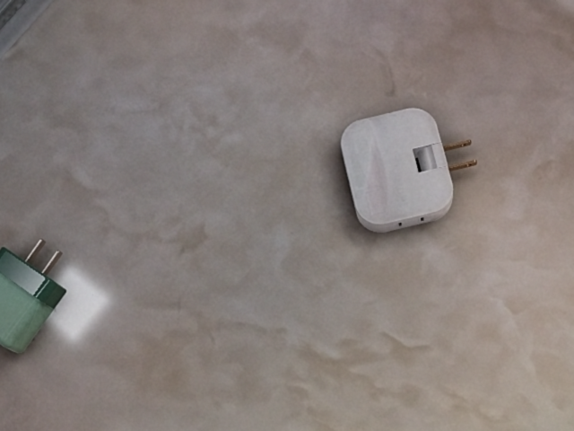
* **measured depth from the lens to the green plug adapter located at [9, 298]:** 0.601 meters
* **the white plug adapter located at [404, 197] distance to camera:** 0.600 meters
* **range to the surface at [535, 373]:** 0.579 meters
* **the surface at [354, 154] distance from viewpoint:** 0.611 meters
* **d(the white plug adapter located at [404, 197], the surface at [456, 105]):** 0.071 meters
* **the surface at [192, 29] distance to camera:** 0.667 meters
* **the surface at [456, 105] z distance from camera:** 0.630 meters
